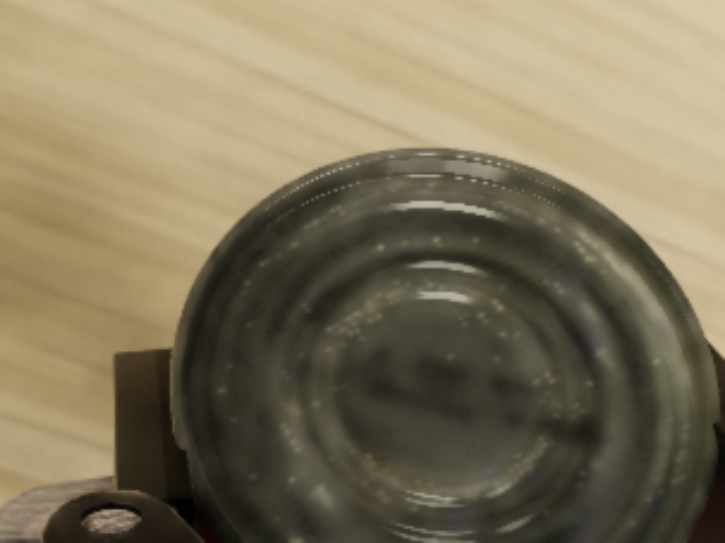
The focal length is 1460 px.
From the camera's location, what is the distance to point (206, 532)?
5.82 inches

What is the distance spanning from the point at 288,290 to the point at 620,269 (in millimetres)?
35

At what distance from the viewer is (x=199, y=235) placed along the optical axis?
0.883 feet

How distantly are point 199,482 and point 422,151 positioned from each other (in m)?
0.043

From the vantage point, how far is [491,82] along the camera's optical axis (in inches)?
10.29

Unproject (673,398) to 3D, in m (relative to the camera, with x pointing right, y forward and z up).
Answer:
(0.030, 0.149, -0.012)

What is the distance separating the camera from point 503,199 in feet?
0.519

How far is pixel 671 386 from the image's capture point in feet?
0.490

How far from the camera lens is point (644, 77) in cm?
26.6

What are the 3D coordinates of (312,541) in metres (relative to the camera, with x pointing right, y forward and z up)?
(-0.005, 0.139, -0.026)

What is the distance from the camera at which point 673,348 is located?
152mm

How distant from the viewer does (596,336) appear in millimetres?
151

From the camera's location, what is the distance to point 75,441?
29.1cm

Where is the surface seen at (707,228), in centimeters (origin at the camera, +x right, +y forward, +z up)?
(6.5, 28.6, 0.8)

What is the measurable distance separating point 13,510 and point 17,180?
133 millimetres
